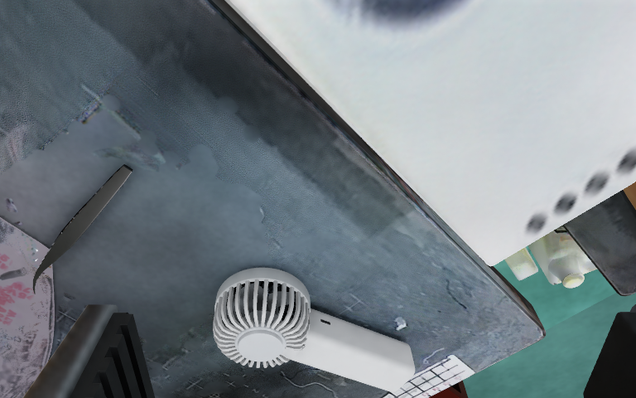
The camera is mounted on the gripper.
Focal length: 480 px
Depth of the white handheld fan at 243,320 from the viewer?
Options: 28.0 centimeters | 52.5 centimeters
28.0 centimeters
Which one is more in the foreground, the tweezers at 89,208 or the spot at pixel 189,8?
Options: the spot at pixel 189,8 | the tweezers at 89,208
the spot at pixel 189,8
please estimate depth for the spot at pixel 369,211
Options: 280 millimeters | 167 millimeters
280 millimeters
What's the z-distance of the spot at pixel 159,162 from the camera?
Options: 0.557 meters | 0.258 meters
0.258 meters
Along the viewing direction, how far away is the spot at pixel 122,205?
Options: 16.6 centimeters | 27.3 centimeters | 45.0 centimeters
27.3 centimeters
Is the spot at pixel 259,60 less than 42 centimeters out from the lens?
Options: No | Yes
Yes
